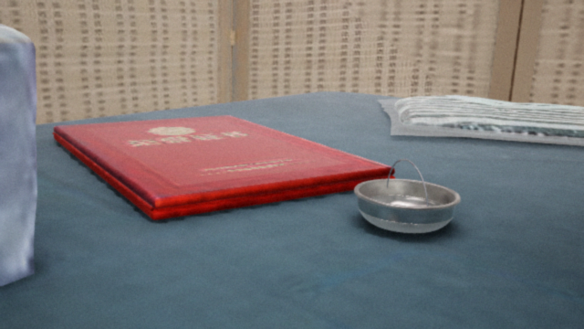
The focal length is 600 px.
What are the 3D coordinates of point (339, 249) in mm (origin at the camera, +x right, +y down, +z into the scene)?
(21, 37, 259)

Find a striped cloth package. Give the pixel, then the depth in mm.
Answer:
(480,121), 539 mm

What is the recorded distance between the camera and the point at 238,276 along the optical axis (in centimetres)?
22.7

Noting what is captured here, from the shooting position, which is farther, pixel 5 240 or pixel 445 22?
pixel 445 22

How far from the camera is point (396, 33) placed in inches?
39.01

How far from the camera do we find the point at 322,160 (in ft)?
1.229

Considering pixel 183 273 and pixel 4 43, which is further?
pixel 183 273

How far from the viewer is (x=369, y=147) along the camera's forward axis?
1.568 feet

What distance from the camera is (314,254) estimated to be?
0.826 feet

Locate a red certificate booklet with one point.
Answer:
(151,176)

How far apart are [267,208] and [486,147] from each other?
0.844ft

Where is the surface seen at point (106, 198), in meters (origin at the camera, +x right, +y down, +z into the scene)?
(-0.099, 0.018, 0.318)

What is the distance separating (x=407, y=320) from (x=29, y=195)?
0.471 feet

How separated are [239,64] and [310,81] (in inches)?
5.49

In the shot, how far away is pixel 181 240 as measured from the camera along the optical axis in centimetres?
26.1

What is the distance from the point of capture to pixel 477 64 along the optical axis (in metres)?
0.953

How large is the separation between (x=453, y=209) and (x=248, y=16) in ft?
2.848

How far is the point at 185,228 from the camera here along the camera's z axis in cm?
27.8

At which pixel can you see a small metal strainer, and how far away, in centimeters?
(395, 214), 27.3 centimeters

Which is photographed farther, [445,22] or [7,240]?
[445,22]
